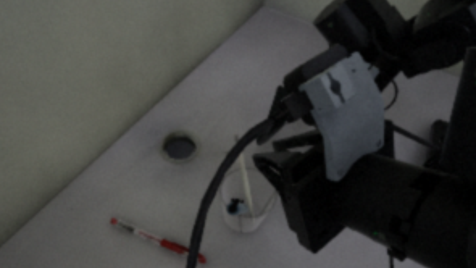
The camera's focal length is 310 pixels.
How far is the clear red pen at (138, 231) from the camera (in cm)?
46.0
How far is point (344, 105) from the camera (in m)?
0.195
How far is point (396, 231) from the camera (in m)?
0.183
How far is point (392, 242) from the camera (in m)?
0.185
